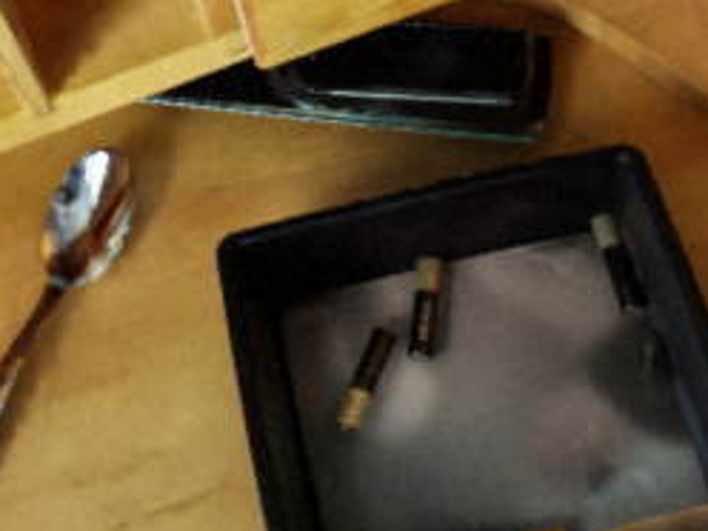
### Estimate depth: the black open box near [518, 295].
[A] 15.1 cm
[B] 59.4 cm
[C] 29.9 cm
B

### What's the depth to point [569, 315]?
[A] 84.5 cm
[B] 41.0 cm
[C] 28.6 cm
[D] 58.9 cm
D

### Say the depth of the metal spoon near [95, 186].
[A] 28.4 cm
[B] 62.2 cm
B

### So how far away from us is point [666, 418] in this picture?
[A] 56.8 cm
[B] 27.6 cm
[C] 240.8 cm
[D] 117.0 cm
A

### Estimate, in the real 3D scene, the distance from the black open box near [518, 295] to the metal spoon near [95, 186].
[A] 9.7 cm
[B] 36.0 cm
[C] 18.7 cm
C

